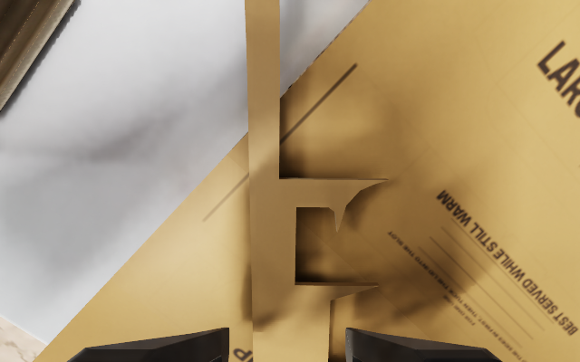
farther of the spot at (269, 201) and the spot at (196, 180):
The spot at (196, 180)
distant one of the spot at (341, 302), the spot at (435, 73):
The spot at (341, 302)
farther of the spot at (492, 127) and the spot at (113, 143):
The spot at (113, 143)
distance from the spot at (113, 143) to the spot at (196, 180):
51 mm
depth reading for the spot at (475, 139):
132 mm
